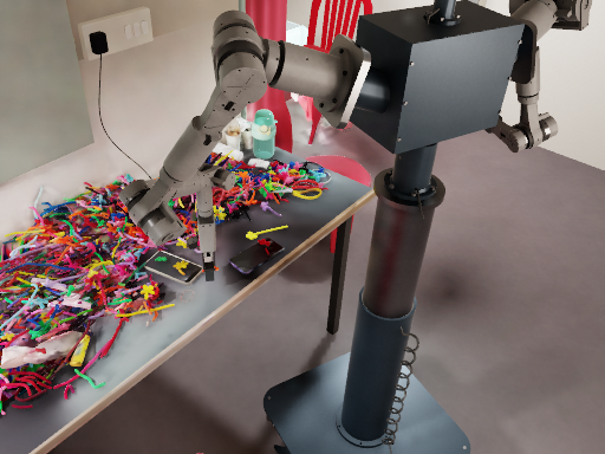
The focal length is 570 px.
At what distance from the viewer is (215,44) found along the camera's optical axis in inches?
36.97

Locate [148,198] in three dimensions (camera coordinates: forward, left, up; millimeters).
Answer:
(1089, 294, 55)

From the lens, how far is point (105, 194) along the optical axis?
1832mm

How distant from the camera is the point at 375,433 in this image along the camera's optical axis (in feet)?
5.835

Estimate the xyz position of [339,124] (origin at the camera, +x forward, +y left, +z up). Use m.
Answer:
(1.016, -0.066, 0.182)

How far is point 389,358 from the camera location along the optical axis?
5.108ft

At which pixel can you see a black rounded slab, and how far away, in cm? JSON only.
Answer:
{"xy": [251, 257], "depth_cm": 171.5}

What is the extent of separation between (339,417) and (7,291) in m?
1.068

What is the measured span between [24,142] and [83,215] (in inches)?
10.51

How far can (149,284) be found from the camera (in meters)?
1.595

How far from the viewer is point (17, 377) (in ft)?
4.299

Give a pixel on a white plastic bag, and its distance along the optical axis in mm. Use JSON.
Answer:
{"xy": [63, 344], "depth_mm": 1385}

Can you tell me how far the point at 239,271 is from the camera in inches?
66.03

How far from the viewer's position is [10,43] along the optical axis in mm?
1420

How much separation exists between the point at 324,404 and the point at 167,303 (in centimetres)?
68.5

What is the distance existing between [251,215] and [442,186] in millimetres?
770

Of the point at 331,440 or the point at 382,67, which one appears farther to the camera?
the point at 331,440

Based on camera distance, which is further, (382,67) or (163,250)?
(163,250)

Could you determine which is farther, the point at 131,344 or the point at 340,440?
the point at 340,440
